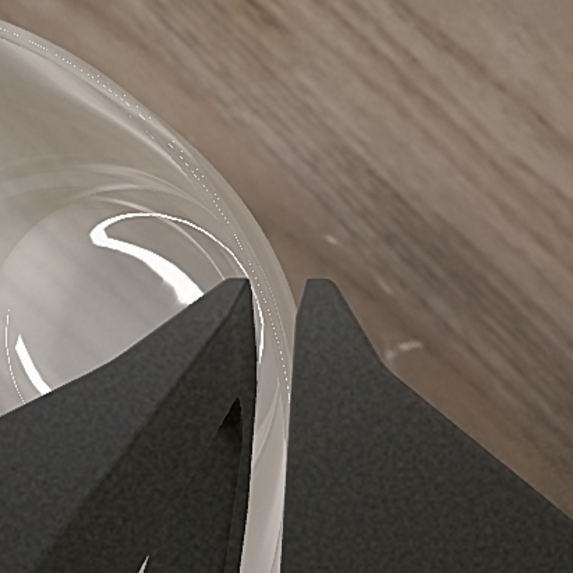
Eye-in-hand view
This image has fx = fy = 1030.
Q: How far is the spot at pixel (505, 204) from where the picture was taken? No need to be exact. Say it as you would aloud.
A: twenty-three centimetres
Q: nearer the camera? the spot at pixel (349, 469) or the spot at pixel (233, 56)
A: the spot at pixel (349, 469)
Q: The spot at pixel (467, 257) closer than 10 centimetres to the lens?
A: nope
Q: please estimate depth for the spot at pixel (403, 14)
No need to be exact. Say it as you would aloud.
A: twenty-four centimetres
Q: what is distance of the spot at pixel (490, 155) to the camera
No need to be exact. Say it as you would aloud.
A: twenty-three centimetres
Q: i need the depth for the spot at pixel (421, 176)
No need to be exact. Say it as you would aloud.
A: twenty-three centimetres
